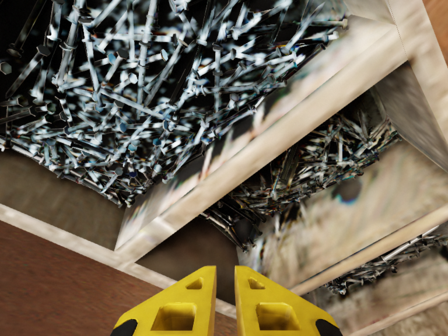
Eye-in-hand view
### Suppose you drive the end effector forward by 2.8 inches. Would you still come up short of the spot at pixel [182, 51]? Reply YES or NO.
NO

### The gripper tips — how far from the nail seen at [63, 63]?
Approximately 3.6 inches

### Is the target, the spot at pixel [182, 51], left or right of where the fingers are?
Left

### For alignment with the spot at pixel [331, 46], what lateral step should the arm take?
Right: 1.4 inches

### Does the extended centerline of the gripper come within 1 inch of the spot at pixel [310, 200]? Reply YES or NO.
NO

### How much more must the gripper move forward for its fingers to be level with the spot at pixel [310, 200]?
Approximately 2.8 inches

